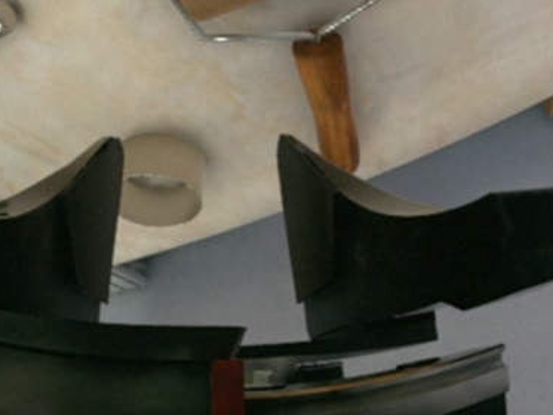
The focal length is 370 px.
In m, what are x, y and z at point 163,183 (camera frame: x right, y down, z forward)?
(-0.089, -0.019, 0.283)

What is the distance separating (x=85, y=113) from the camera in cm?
21.0

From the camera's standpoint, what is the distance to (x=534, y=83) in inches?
9.44

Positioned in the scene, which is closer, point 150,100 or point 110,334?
point 110,334

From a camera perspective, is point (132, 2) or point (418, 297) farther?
point (132, 2)

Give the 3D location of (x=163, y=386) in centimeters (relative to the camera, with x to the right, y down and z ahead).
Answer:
(-0.9, 1.6, 2.9)

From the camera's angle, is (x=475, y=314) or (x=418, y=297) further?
(x=475, y=314)

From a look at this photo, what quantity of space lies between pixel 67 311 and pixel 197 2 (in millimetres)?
117

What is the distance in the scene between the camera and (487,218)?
0.043 meters

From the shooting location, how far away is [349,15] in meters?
0.158

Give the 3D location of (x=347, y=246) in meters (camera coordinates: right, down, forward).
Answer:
(0.018, 0.010, 0.092)

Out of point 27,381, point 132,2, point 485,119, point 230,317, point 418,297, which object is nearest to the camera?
point 27,381

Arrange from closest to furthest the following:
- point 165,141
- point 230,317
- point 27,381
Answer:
point 27,381, point 165,141, point 230,317

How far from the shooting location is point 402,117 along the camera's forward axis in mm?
254

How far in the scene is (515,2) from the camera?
0.582ft

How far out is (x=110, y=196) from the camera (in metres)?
0.123

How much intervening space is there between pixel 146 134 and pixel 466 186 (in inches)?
11.75

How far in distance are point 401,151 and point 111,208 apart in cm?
23.2

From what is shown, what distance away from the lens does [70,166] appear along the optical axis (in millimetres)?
98

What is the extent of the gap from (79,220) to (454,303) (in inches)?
3.51

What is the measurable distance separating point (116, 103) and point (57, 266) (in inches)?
6.18

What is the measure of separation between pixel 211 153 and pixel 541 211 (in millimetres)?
237

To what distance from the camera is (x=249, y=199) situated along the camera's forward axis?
316 millimetres
